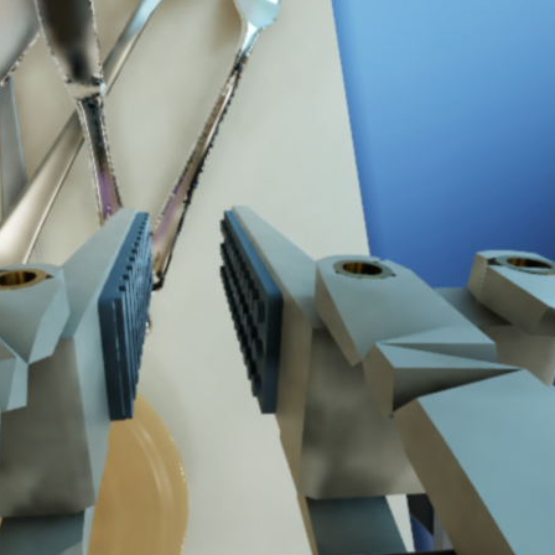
> I'm trying to figure out how much farther back point x=239, y=332 is than point x=83, y=314. Any idea?
Around 3.3 cm
> What's the camera depth reading for point x=235, y=307?
Around 8.2 cm
> please estimate depth for point x=124, y=216
Around 8.8 cm
> What's the camera-distance offset of point x=472, y=307 beyond point x=445, y=468?
Around 2.8 cm
> Checking: how far is point x=231, y=276 from my camera right now?
Around 8.3 cm
> How far apart are point x=472, y=307 and point x=239, y=332 in real space, point to point?
Around 3.8 cm
